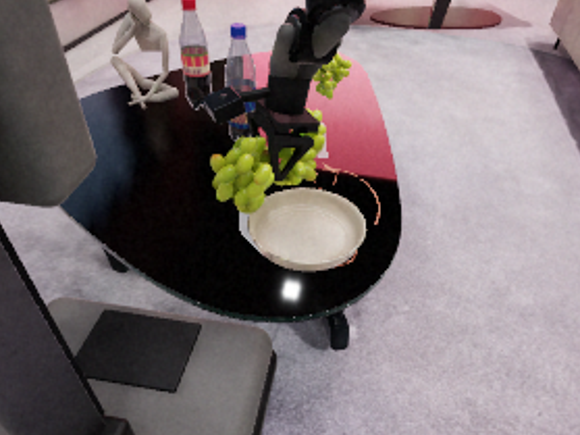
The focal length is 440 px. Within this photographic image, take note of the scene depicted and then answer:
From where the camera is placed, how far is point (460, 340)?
3.463 feet

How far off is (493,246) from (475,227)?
94mm

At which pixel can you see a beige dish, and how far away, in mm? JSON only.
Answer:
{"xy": [281, 223], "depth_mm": 791}

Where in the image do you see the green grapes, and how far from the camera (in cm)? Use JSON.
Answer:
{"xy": [235, 175], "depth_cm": 61.9}

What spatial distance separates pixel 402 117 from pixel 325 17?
5.186ft

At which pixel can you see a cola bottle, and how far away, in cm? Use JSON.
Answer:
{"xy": [194, 28], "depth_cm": 102.9}

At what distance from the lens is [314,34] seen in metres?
0.529

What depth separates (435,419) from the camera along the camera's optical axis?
0.888 meters

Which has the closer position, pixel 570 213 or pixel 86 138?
pixel 86 138

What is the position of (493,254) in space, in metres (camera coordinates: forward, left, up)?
(1.310, -0.612, -0.124)

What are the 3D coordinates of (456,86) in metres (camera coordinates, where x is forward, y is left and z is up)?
(2.297, -0.833, 0.622)

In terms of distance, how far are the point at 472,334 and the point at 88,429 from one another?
2.932 ft

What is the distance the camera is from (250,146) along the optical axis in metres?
0.601

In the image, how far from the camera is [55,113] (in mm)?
394

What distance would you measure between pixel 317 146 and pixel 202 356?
421 mm

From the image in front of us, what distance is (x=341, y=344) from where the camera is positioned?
1.004m

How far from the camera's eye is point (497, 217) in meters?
1.457

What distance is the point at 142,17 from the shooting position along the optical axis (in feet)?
3.488
